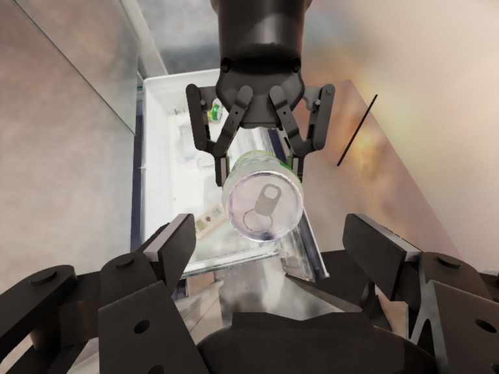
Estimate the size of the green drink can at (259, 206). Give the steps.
Physical size ≈ 6.2 cm
Endpoints: (244, 237), (282, 162)
Apparent size = √((282 − 244)² + (237 − 162)²) = 84 px
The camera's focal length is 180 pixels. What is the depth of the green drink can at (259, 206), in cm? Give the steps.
Distance = focal length × physical size ÷ apparent size = 180 × 6.2 ÷ 84 = 13.3 cm
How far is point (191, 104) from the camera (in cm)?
16.4
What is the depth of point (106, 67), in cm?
38.4
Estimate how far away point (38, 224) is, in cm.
19.7
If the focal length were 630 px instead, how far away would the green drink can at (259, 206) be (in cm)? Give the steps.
Distance = focal length × physical size ÷ apparent size = 630 × 6.2 ÷ 84 = 46.5 cm
